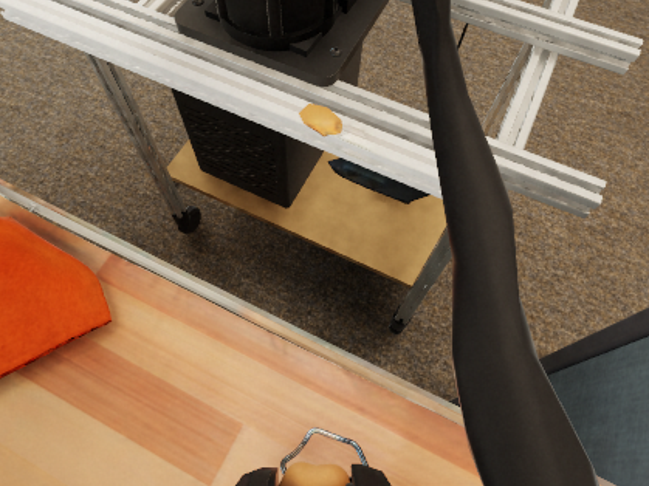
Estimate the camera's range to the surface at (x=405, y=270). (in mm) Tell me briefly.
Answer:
Measured from the camera, the surface at (x=405, y=270) is 657 mm away.
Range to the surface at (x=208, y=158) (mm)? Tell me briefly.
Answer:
The surface at (x=208, y=158) lies at roughly 670 mm from the camera.
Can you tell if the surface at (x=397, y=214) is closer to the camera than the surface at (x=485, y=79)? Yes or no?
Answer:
Yes.
